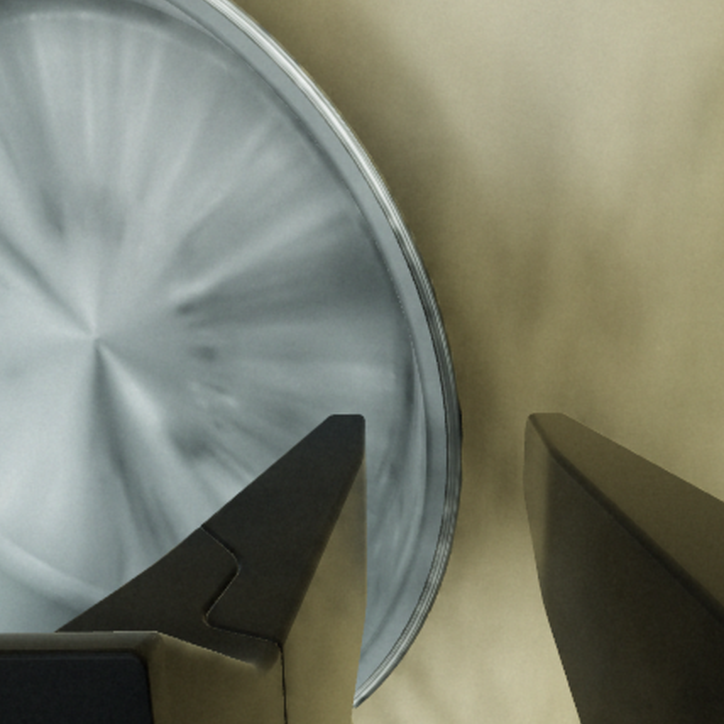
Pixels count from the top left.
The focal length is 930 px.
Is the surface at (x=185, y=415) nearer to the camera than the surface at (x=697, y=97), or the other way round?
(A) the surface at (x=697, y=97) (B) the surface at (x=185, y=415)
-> (A)
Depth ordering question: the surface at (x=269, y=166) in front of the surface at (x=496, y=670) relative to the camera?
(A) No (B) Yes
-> (B)
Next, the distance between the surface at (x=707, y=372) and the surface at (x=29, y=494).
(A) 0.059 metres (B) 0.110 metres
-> (B)
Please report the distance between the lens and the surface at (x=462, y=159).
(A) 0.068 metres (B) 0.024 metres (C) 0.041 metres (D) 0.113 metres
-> (D)
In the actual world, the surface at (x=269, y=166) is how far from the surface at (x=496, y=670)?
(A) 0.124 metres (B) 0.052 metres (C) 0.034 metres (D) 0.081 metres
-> (D)
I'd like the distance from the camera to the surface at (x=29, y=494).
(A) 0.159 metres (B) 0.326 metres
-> (A)
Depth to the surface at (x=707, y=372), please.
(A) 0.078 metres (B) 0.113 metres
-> (B)
